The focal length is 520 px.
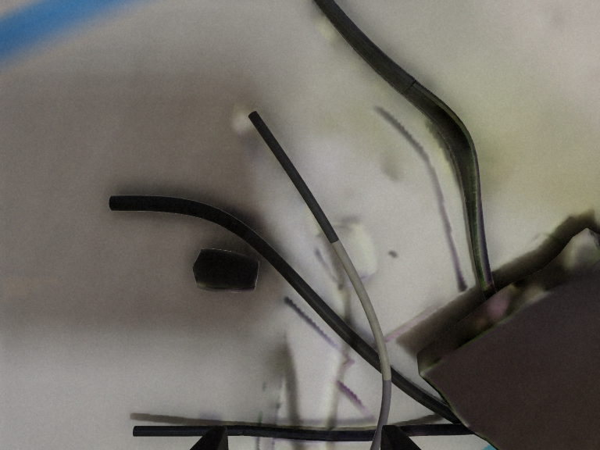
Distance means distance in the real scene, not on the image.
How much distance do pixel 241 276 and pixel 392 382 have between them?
2.38 inches

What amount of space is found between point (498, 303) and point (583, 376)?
3.5 centimetres

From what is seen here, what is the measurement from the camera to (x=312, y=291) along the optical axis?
15.7cm

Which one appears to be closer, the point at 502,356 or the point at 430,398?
the point at 502,356

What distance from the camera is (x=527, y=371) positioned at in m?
0.153

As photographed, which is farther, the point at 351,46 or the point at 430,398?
the point at 430,398

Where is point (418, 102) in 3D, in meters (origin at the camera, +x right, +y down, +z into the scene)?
(0.029, -0.030, 0.130)

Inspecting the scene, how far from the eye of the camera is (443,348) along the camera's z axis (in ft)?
0.503

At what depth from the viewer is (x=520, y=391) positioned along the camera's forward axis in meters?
0.156

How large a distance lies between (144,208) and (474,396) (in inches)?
4.37

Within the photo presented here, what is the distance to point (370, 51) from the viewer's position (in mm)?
125

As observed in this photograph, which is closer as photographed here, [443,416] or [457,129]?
[457,129]

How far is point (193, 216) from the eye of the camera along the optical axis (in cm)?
14.7

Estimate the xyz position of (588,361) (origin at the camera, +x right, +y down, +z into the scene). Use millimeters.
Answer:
(84, 40, 153)

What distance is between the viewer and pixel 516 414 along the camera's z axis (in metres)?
0.160

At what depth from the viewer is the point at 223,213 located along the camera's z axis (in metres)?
0.147

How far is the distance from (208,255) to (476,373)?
8.5cm
